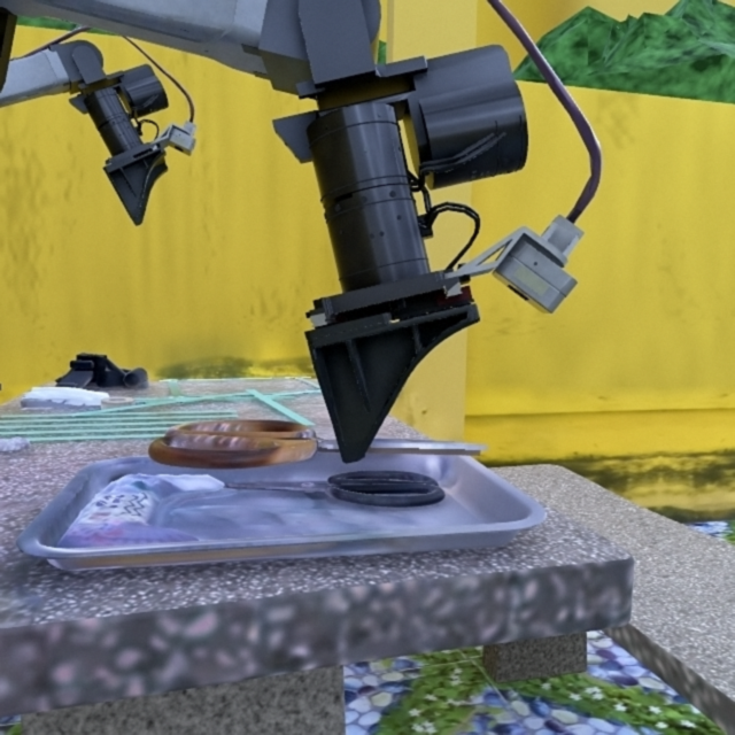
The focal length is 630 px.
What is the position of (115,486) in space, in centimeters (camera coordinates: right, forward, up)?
(-18.0, 45.3, -8.5)

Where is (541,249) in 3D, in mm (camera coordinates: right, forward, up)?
(100, 364, 68)

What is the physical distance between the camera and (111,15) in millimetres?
370

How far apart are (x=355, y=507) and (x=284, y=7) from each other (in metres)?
0.32

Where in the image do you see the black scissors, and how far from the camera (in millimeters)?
(335, 488), 467 millimeters

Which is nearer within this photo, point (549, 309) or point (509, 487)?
point (549, 309)

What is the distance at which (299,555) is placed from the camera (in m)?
0.35

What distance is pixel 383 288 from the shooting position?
363 mm

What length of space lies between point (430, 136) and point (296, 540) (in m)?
0.24

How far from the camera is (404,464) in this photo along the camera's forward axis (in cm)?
53.7

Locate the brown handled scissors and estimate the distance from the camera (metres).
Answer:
(238, 445), 0.401 metres

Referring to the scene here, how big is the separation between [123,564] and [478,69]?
1.123 feet

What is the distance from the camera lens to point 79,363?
1.07 metres

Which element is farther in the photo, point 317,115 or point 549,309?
point 317,115

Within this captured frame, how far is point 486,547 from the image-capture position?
0.37m

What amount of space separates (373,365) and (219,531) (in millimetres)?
143

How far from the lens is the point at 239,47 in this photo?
368 millimetres

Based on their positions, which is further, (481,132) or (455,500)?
(455,500)

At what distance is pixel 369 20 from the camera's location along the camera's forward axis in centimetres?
35.6
